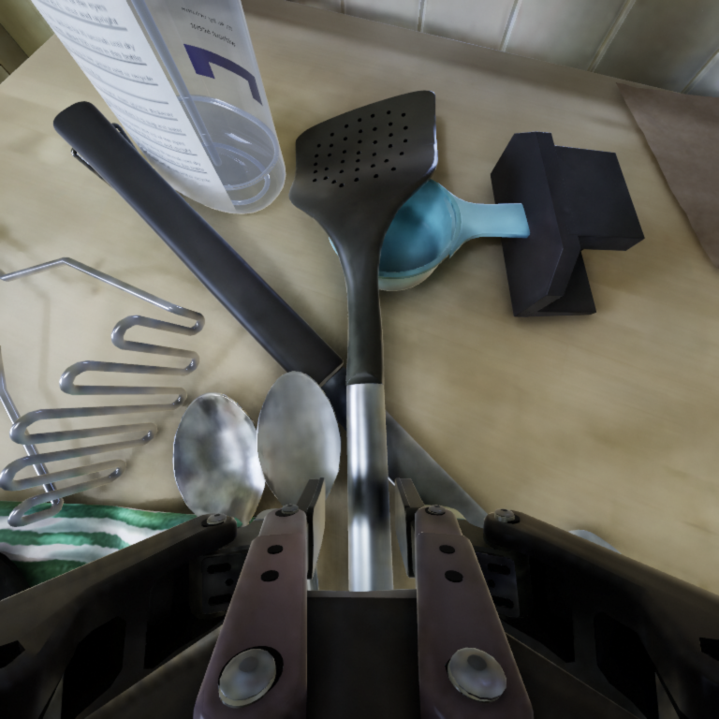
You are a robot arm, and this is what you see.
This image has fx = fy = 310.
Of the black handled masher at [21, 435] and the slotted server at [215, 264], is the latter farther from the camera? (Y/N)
Y
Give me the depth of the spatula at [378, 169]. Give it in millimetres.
That's 171 millimetres.
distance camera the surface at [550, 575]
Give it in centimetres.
Maybe 7.8 centimetres.
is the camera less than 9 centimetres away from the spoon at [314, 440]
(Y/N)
N
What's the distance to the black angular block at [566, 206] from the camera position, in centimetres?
That's 15.2 centimetres.
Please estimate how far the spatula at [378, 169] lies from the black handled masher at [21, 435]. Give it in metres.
Straight line: 0.194 metres.
